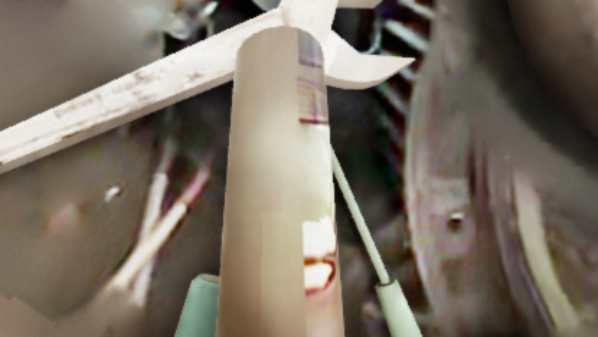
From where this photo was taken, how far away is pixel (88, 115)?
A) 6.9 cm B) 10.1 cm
B) 10.1 cm
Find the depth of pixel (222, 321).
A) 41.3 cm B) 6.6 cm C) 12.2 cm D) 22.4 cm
B) 6.6 cm
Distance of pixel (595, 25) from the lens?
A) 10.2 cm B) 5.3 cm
A) 10.2 cm
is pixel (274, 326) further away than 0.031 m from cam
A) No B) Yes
B) Yes
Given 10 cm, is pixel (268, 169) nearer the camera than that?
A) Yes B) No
A) Yes
